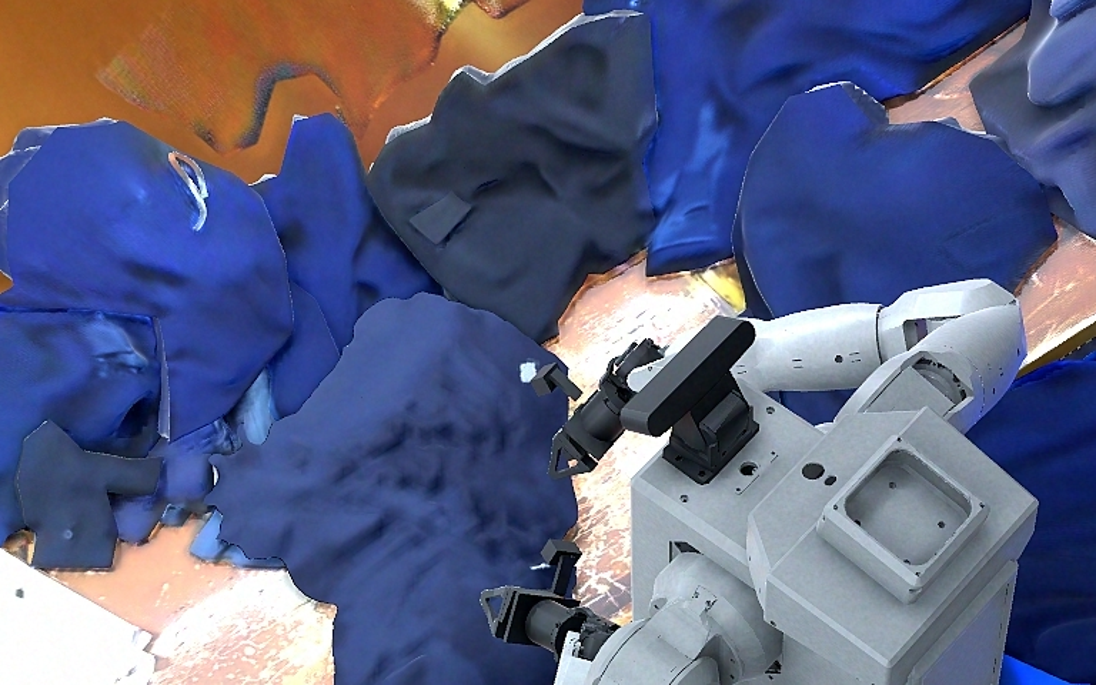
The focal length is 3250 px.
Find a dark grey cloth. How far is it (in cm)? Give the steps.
Position in the image: (86, 517)
Endpoints: (56, 567), (93, 452)
Size in pixels = √((93 - 56)² + (567 - 452)²) = 121 px
Actual size ≈ 16.4 cm
Depth = focal length × actual size / size in pixels = 3250 × 16.4 / 121 = 440.5 cm
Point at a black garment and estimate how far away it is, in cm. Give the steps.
Position in the image: (580, 103)
Endpoints: (463, 67), (637, 253)
Size in pixels = √((637 - 463)² + (253 - 67)²) = 255 px
Actual size ≈ 38.2 cm
Depth = focal length × actual size / size in pixels = 3250 × 38.2 / 255 = 486.9 cm
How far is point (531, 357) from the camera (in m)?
4.54
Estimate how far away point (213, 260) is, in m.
4.49
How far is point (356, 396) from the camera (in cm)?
448.3
